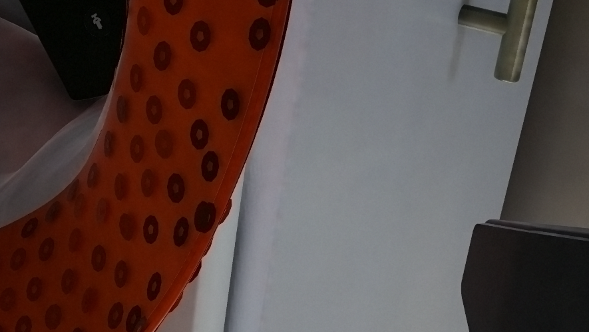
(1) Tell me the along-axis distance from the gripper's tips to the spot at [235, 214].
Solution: 13.4cm
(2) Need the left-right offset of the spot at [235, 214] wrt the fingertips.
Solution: 0.5cm to the right
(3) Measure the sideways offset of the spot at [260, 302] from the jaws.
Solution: 1.2cm to the right
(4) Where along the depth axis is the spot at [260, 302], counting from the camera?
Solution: 31.5cm
